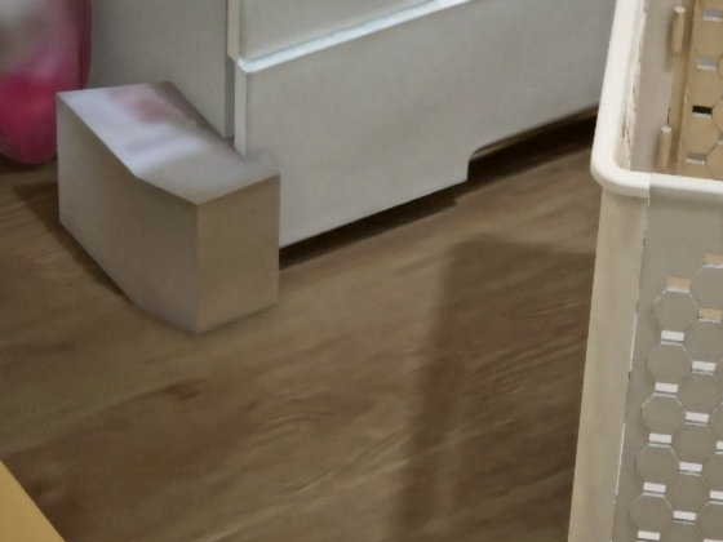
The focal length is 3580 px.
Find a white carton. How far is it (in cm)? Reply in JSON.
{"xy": [191, 205], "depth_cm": 266.6}
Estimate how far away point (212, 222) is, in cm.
268.3
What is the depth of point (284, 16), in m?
2.65
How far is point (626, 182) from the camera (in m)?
2.09
